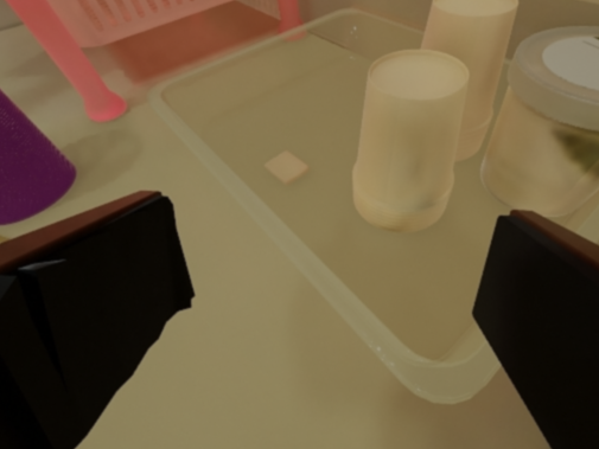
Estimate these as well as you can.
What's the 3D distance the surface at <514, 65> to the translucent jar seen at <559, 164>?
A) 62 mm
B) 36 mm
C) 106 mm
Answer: A
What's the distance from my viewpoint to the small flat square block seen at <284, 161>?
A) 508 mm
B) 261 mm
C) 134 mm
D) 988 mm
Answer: B
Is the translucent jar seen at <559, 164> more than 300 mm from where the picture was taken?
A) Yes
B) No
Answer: B
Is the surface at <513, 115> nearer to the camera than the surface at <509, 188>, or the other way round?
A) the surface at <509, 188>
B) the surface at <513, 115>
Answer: B
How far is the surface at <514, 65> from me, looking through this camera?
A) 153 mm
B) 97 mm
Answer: A
